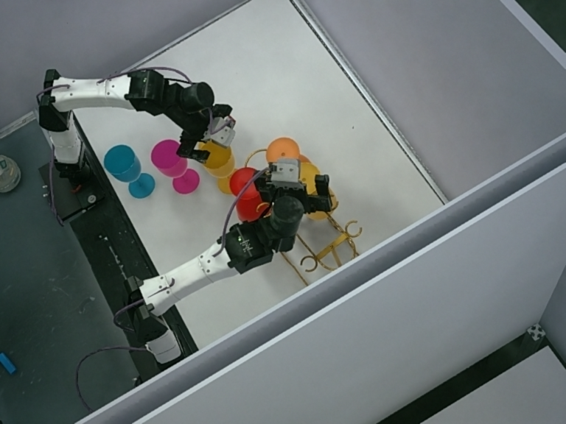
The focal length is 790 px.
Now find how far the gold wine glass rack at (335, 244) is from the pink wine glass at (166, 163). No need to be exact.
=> 0.6 meters
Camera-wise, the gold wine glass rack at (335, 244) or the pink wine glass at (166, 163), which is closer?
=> the gold wine glass rack
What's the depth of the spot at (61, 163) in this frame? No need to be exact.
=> 2.0 meters
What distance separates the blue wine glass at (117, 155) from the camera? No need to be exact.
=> 2.0 meters
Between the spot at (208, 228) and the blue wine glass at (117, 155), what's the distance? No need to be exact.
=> 0.3 meters
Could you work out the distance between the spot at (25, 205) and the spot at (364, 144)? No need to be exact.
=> 0.9 meters
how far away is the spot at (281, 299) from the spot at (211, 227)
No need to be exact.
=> 0.3 meters
